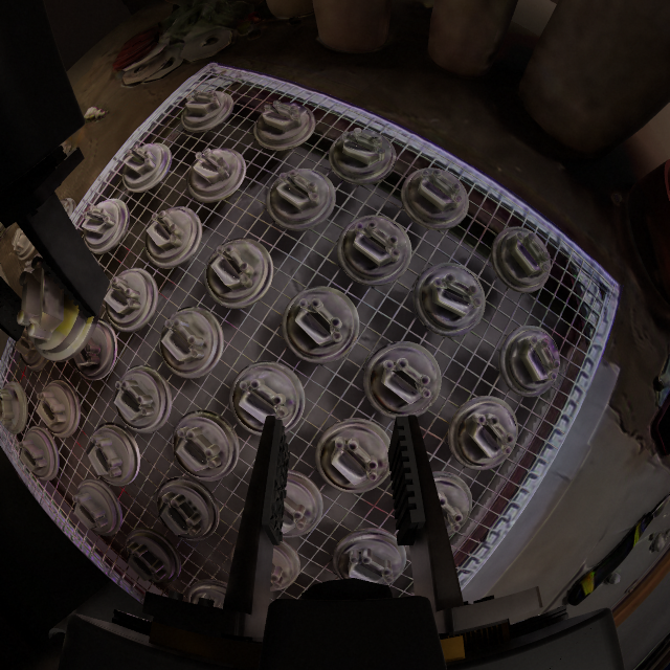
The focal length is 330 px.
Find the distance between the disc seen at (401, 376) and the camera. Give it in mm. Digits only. 266
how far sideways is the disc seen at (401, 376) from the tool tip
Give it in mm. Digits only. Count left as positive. -53
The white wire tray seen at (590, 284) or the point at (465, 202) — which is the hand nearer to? point at (465, 202)
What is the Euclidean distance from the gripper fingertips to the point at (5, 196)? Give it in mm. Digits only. 152
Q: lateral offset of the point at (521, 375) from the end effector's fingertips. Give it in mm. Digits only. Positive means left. -163
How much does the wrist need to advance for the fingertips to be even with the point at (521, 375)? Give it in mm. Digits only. 113
